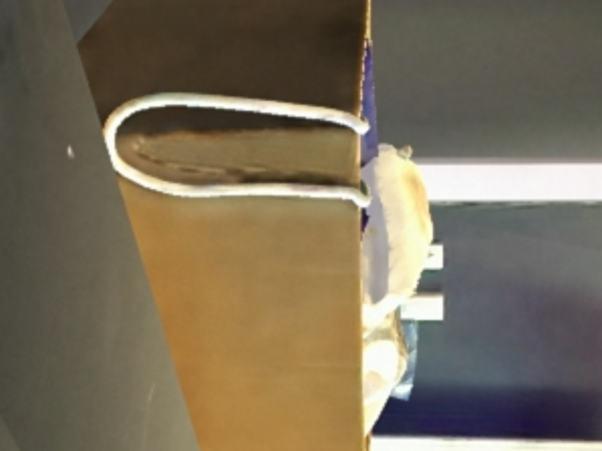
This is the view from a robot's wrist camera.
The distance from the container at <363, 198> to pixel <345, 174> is 2.1 centimetres.
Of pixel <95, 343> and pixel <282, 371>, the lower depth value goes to pixel <95, 343>.
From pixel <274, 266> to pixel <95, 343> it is 35.6 centimetres.
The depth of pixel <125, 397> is 45.6 centimetres.
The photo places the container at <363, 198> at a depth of 71.9 centimetres.
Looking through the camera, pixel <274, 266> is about 75.9 centimetres away.
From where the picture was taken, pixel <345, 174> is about 71.9 centimetres away.
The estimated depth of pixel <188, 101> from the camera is 68.1 centimetres.
